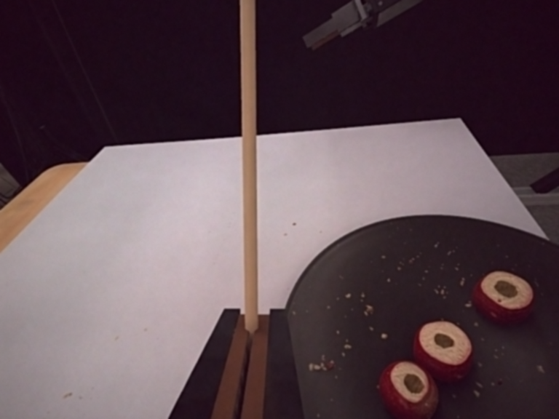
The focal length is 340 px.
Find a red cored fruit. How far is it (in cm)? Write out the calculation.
Location: (434, 340)
Edges: (443, 321), (443, 380)
Size in the image = 380 − 321 = 59 px
Real size ≈ 3.1 cm
Distance = focal length × real size / size in the image = 340 × 3.1 / 59 = 17.9 cm
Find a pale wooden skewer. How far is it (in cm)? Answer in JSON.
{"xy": [252, 279], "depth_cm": 6.7}
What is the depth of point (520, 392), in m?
0.174
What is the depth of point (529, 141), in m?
1.333
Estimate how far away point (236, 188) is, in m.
0.370
